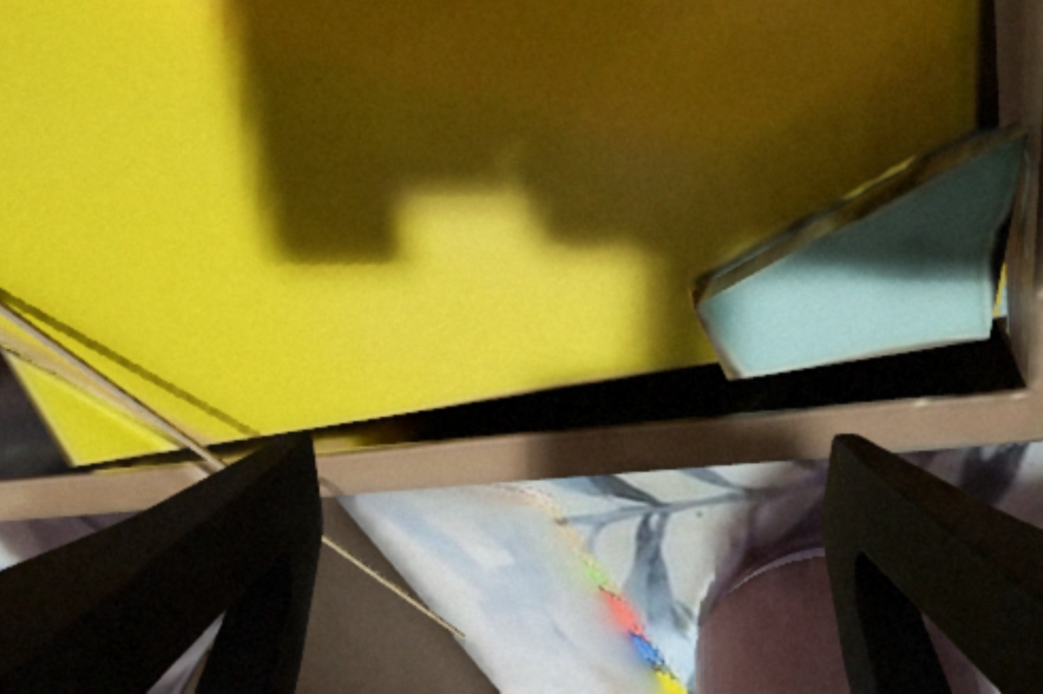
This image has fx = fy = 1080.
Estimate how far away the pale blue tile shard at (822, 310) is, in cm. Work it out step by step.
True span ≈ 4.8 cm
Edges: (719, 359), (1010, 223)
Span in pixels = √((1010 - 719)² + (359 - 223)²) = 321 px
Distance from the camera = focal length · true span / span in pixels = 1080 · 4.8 / 321 = 16.1 cm
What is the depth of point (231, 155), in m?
0.158
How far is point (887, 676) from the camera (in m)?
0.110
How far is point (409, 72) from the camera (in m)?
0.151
